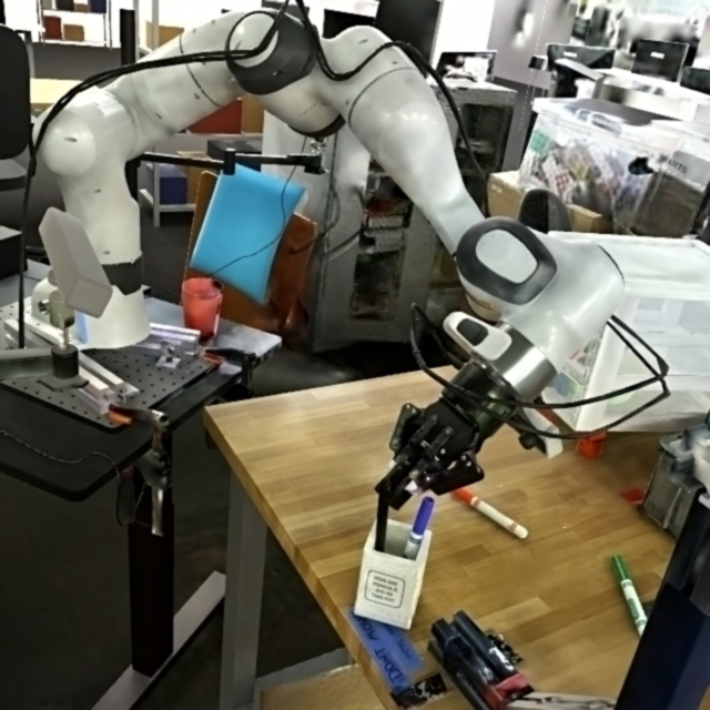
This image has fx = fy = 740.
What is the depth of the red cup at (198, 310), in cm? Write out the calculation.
Physical size ≈ 6.8 cm
Endpoints: (183, 310), (219, 310)
Apparent size = 219 - 183 = 36 px
Distance = focal length · physical size / apparent size = 740 · 6.8 / 36 = 139.8 cm
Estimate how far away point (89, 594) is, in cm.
183.5
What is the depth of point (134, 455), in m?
1.114
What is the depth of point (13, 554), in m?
1.925
